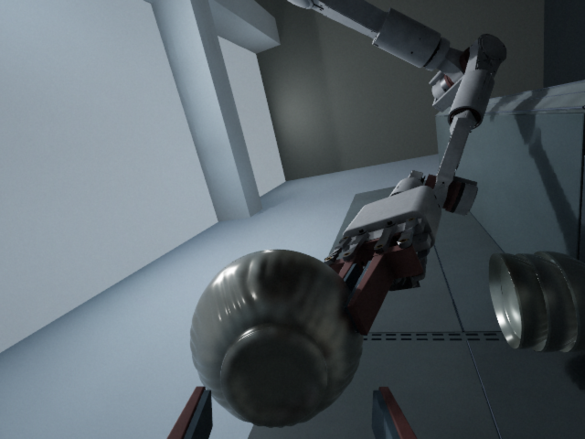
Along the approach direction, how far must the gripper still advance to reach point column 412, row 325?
34.3 cm along the approach axis.
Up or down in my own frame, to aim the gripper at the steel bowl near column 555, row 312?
Move the gripper down.
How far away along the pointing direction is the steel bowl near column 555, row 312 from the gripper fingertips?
14.8 cm along the approach axis.
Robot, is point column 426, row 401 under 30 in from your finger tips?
yes
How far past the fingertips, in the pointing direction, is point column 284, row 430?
20.9 cm in the pointing direction.
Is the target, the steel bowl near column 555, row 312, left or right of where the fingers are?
From what I can see, right.
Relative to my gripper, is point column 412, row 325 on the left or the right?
From what I can see, right.
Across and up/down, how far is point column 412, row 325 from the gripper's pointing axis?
Go 21.5 cm right and 15.3 cm down.
